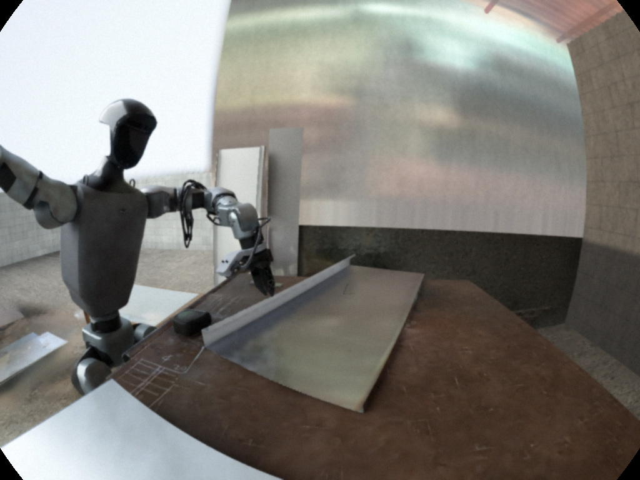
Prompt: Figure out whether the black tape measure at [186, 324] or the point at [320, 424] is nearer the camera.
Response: the point at [320, 424]

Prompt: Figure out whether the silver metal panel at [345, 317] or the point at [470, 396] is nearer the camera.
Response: the point at [470, 396]

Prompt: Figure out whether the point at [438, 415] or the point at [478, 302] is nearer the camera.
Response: the point at [438, 415]

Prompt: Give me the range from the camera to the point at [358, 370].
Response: 42.7 centimeters

